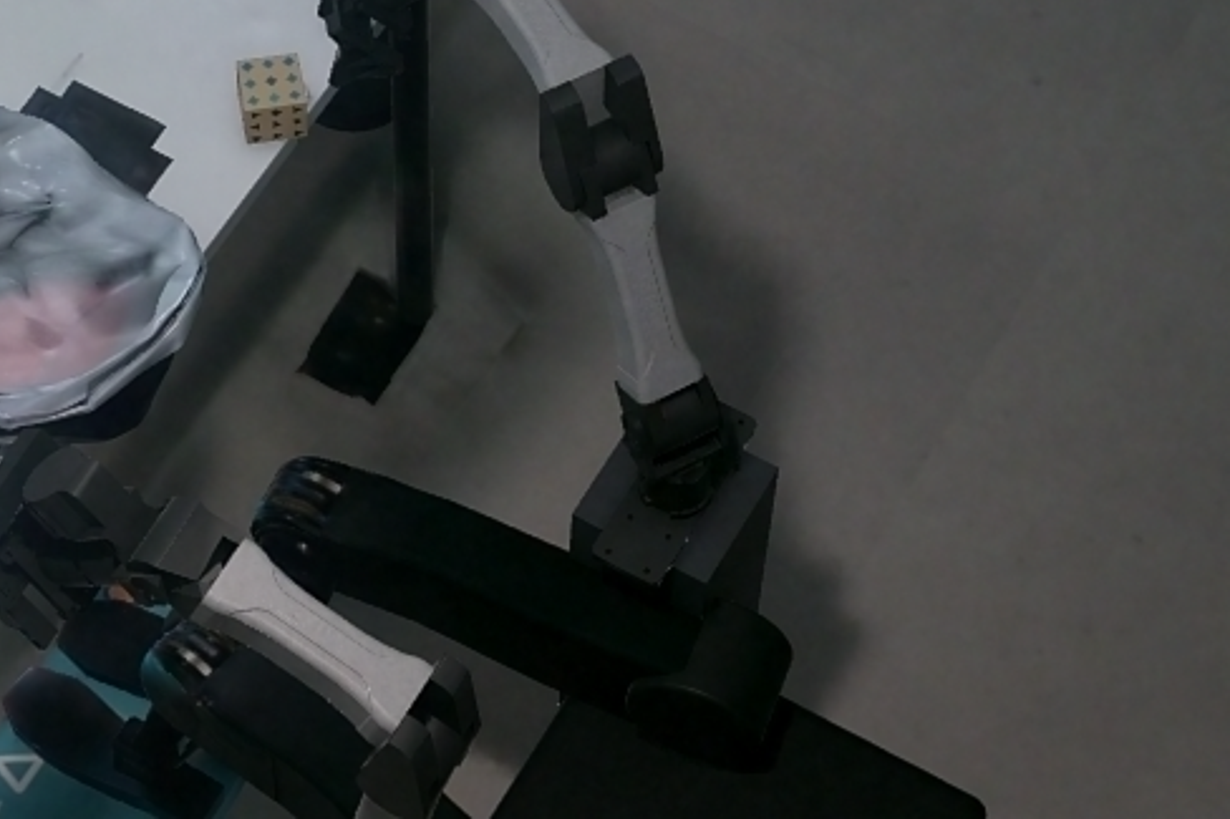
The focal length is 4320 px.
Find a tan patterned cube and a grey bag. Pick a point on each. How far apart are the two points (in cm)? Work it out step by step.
Tan patterned cube: at (265, 89), depth ≈ 402.0 cm
Grey bag: at (28, 293), depth ≈ 394.3 cm
Difference in the image plane ≈ 28.5 cm
Depth difference = 402.0 − 394.3 = 7.7 cm
Total distance = √(difference in the image plane² + depth difference²) = √(28.5² + 7.7²) = 29.5 cm
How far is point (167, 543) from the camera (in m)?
3.322
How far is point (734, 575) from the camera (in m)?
4.014
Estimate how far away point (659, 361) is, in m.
3.815
